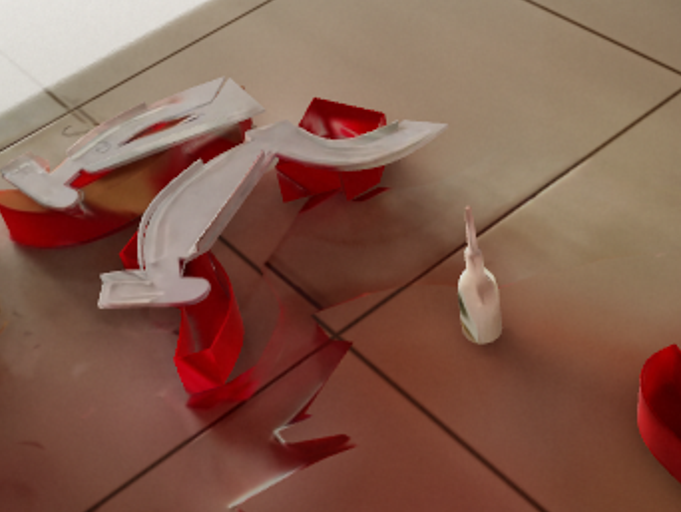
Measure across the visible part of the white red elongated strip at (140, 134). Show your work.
True size ≈ 21.1 cm
Opposite edges: (23, 193), (238, 86)
Apparent size = √((238 − 23)² + (193 − 86)²) = 240 px
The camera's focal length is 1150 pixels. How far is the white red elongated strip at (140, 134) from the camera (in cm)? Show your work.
Depth = focal length × true size ÷ apparent size = 1150 × 21.1 ÷ 240 = 101.1 cm
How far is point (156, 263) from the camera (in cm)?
87.7
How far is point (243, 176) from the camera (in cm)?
93.6
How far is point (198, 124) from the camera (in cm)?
99.6
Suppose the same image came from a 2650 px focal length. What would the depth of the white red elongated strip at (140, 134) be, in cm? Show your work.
Depth = focal length × true size ÷ apparent size = 2650 × 21.1 ÷ 240 = 233.0 cm
